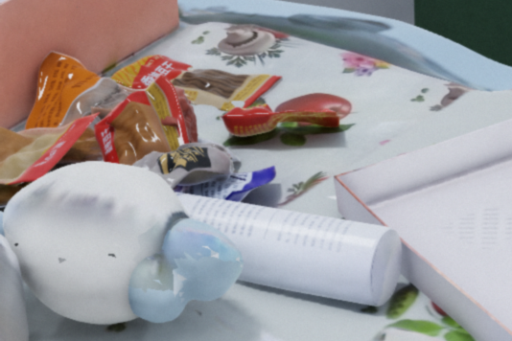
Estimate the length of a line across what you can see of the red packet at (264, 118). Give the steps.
Actual span ~ 9.2 cm
Opposite edges: (223, 123), (335, 112)
Span in the image = sqrt((335 - 223)**2 + (123 - 112)**2) = 113 px
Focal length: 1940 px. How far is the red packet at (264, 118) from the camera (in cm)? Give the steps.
Depth = focal length * actual span / span in the image = 1940 * 9.2 / 113 = 157.9 cm
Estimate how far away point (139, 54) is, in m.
1.781
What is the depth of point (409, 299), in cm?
135.8
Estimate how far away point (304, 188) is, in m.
1.526
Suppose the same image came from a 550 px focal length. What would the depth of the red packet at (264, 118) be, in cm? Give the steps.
Depth = focal length * actual span / span in the image = 550 * 9.2 / 113 = 44.8 cm
